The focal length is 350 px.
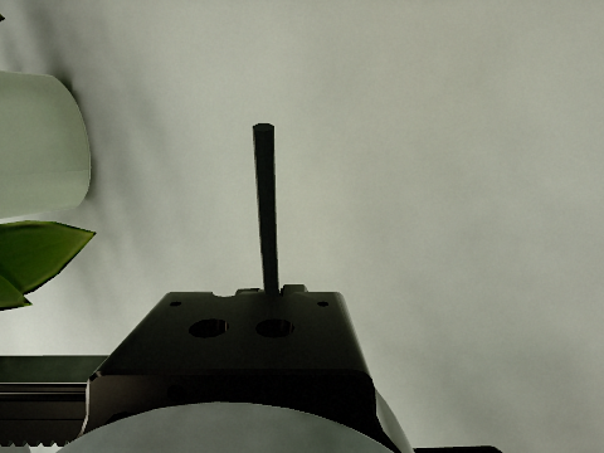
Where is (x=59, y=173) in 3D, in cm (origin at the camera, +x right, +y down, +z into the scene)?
(-20.5, -4.5, 29.5)

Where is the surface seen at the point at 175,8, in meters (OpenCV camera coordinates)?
(-0.077, -0.132, 0.212)

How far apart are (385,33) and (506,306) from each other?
119 mm

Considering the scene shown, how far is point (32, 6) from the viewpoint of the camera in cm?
32.1

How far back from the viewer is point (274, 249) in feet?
0.371

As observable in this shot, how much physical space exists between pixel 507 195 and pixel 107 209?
311mm

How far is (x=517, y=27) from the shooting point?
0.394 ft

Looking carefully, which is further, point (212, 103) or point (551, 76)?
point (212, 103)

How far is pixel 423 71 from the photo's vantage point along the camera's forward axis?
5.50 inches

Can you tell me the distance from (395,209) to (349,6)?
0.089m

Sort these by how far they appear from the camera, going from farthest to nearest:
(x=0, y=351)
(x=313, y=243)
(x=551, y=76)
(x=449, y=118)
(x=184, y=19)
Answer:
(x=0, y=351) → (x=184, y=19) → (x=313, y=243) → (x=449, y=118) → (x=551, y=76)

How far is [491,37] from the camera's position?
12.5 cm

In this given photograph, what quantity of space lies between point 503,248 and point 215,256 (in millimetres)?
170

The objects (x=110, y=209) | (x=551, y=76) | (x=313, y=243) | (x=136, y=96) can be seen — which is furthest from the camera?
(x=110, y=209)

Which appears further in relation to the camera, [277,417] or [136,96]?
[136,96]

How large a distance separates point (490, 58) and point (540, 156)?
39 mm

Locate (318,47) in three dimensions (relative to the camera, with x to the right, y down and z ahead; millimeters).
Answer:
(8, -82, 163)

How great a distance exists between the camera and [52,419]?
0.197 feet

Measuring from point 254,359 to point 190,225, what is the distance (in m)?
0.216

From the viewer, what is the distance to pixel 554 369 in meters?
0.135

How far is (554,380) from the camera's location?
0.136 meters

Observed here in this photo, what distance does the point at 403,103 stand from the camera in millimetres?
147

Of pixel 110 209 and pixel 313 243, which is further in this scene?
pixel 110 209
